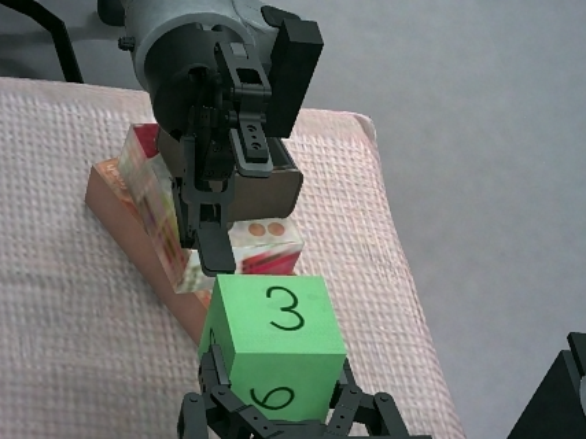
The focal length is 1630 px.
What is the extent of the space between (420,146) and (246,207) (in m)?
1.516

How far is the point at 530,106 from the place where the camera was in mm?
2967

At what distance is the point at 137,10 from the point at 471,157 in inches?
67.30

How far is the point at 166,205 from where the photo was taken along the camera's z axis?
1300 mm

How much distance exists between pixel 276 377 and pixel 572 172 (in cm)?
196.0

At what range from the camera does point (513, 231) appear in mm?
2700

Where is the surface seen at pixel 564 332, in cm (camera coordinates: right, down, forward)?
(42.7, 17.8, 255.9)

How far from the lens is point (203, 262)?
1076 mm

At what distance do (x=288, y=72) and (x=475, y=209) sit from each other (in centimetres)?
159.7

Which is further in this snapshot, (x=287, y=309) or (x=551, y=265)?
(x=551, y=265)

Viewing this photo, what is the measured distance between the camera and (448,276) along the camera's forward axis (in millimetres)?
2573

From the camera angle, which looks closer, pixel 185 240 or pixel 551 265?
pixel 185 240

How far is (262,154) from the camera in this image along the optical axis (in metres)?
1.016

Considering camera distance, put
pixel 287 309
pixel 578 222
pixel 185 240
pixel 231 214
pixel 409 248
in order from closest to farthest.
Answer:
pixel 287 309 → pixel 185 240 → pixel 231 214 → pixel 409 248 → pixel 578 222

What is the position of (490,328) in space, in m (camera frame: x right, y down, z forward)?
(0.305, 0.169, 2.516)

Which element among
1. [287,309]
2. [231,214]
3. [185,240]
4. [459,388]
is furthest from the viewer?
[459,388]

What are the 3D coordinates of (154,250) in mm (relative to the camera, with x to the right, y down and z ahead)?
(-113, 25, 1333)

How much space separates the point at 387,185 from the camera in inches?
105.79

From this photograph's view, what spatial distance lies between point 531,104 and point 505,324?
584mm

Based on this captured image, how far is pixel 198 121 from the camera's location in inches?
42.51

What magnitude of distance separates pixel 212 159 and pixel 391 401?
0.701 feet

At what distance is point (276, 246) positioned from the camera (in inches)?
51.15

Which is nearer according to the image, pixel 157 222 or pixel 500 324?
pixel 157 222
